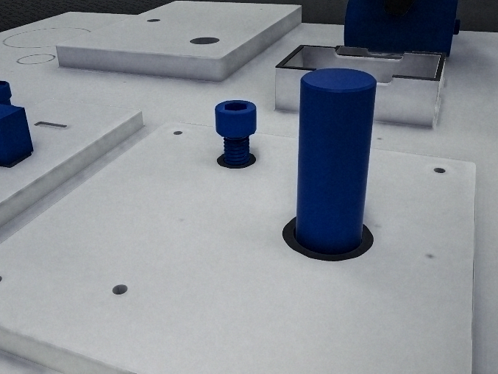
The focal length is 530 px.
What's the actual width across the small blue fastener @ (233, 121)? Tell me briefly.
The small blue fastener @ (233, 121) has a width of 12 mm.
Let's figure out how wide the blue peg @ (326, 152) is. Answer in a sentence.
From the image, the width of the blue peg @ (326, 152) is estimated at 16 mm.
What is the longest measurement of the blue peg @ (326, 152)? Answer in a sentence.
The physical length of the blue peg @ (326, 152) comes to roughly 43 mm.
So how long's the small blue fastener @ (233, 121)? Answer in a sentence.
Based on the photo, the length of the small blue fastener @ (233, 121) is estimated at 21 mm.
